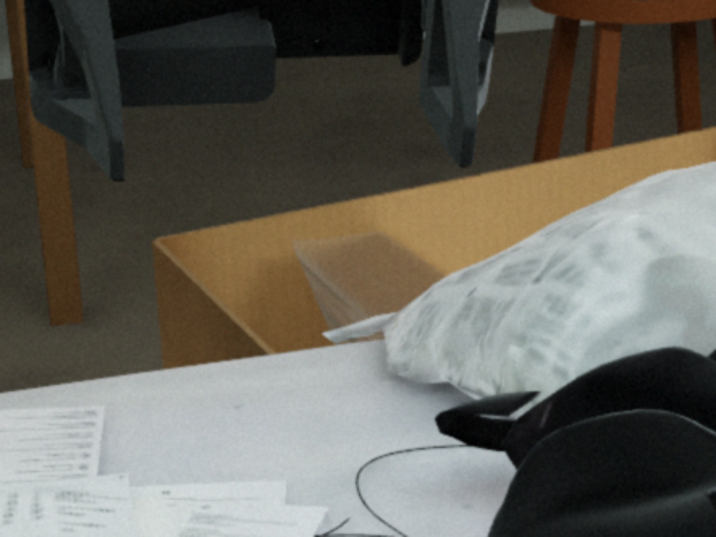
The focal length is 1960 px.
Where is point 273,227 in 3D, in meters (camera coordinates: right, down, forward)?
(-0.067, -0.033, 1.560)

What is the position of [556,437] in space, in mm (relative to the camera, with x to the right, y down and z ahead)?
(63, 54, 623)

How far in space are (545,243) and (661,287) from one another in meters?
0.071

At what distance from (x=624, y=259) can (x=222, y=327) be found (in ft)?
2.132

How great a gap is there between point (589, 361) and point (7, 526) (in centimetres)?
22.7

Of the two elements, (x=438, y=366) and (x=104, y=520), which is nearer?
(x=104, y=520)

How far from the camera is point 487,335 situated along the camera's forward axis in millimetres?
793

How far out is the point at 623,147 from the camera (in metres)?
1.663

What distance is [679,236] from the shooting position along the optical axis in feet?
2.554

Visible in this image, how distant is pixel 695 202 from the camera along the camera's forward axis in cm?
82.0

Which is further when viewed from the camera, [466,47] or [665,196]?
[665,196]

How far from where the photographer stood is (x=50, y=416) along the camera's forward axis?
0.819 meters

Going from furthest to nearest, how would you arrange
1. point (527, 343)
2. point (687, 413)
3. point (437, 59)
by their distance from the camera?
point (527, 343), point (687, 413), point (437, 59)

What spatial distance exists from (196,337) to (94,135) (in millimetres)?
941

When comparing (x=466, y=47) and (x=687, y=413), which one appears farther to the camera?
(x=687, y=413)

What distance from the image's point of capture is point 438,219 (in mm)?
1615

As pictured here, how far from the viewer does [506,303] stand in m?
0.796

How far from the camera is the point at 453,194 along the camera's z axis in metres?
1.614

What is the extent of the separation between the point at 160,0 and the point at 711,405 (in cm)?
22.2

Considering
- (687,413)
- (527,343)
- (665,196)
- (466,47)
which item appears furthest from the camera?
(665,196)

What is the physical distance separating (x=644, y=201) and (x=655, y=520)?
30.8 cm

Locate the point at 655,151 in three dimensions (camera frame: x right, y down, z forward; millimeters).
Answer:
(254, -100, 1676)

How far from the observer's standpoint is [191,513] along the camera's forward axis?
0.728 m
